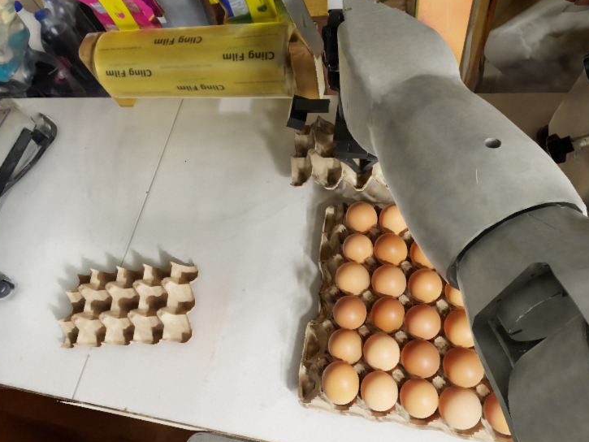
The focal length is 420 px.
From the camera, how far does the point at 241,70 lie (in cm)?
70.7

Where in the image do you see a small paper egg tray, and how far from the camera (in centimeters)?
(110, 305), 67.8 centimeters

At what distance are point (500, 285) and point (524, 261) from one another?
0.021 meters

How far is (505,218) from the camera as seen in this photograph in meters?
0.256

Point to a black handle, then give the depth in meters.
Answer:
(6, 288), 0.709 meters

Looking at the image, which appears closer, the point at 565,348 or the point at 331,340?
the point at 565,348

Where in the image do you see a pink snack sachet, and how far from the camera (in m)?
[98, 1], 0.754 m

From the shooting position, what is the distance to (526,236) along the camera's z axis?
0.774 feet

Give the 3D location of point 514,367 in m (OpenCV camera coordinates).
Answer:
(0.123, 0.082, 0.237)

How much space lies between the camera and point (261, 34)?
0.690 m

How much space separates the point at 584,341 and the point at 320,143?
53.3 cm

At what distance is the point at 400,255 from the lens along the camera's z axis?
567mm

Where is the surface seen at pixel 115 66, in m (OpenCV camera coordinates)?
(-0.324, -0.281, 0.763)

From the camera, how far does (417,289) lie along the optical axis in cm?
53.8

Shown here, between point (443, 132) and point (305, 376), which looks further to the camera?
point (305, 376)

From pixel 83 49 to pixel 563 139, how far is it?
800 mm

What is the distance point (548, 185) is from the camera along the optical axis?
0.826 feet

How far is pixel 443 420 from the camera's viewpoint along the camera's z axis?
48.6cm

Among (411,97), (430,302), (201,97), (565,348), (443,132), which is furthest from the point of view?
(201,97)

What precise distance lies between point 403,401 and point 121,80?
707 millimetres

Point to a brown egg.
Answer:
(422, 404)
